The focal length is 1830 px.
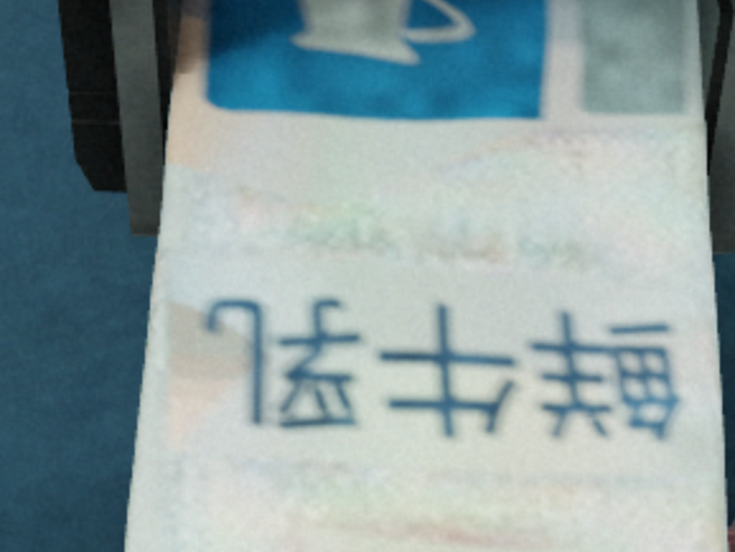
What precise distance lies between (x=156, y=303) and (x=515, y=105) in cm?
5.1

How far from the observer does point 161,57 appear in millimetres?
219

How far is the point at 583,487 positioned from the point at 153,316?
0.051 m

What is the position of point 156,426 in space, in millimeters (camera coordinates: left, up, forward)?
(23, -16, 196)

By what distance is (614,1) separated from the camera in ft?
0.752

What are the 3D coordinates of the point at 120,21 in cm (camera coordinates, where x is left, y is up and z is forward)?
(2.9, 3.0, 21.6)

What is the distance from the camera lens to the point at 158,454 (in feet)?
0.638

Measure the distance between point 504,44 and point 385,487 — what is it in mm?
62

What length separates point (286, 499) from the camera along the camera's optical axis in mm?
192

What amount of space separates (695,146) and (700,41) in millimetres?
16

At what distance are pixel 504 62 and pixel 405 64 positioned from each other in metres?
0.012

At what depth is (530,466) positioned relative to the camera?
0.643 ft

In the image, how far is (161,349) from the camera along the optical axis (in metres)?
0.201

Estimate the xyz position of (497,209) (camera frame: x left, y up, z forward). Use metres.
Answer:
(-0.015, 0.008, 0.213)

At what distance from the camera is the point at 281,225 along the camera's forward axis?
0.211m

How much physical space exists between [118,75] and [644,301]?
6.9 centimetres

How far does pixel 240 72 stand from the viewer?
0.222m

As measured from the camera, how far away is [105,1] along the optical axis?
0.219 meters
